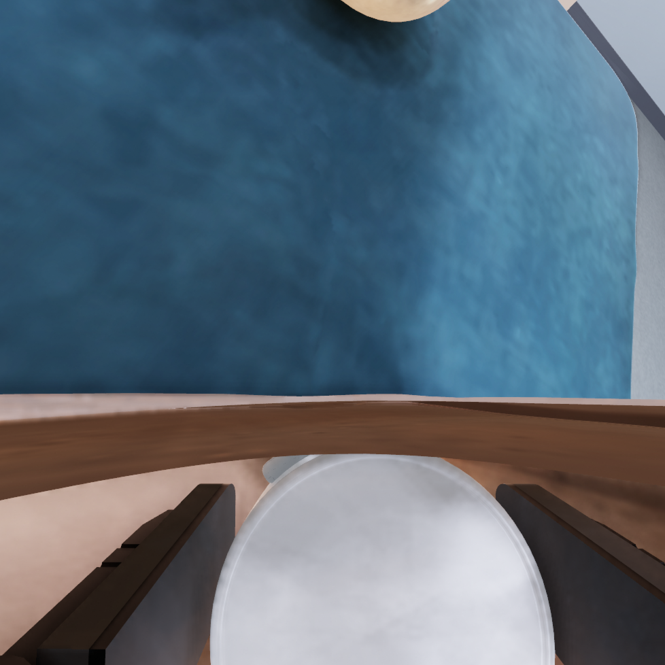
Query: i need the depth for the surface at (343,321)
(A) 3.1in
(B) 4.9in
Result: (B)
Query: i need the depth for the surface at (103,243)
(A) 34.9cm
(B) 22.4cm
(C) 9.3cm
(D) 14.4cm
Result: (C)
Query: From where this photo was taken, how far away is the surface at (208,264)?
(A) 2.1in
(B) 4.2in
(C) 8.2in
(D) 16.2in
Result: (B)
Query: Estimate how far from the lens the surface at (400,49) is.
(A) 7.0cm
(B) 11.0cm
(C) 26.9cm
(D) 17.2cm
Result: (D)
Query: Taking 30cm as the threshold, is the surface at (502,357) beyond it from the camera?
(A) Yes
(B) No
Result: (B)
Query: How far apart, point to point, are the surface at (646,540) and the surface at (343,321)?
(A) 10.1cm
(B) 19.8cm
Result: (A)
